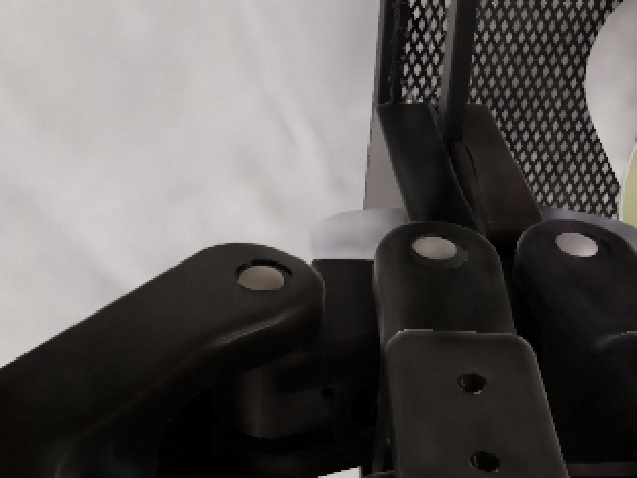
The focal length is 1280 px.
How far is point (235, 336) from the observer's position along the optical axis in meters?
0.113

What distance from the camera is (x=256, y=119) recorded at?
219mm

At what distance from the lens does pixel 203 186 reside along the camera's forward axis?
22.4 cm

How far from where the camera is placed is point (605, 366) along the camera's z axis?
11.0 centimetres

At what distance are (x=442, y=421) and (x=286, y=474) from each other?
3.4cm

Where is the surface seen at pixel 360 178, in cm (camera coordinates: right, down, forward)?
(0.7, -1.1, 22.6)

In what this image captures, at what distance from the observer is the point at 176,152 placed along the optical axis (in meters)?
0.221

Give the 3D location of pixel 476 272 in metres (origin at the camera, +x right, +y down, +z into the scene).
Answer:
(0.015, 0.003, 0.124)

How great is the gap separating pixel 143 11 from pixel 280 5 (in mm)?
22

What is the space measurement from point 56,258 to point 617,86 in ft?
0.333

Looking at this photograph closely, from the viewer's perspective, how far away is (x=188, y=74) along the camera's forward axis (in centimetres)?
21.4

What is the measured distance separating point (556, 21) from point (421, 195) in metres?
0.076

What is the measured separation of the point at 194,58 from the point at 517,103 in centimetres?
5.4

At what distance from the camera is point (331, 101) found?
0.219m

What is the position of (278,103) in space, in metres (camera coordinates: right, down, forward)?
(-0.007, -0.023, 0.218)

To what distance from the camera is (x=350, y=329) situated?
0.407 feet

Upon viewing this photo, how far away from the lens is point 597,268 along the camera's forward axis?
0.412 feet

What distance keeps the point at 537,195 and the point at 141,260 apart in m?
0.071
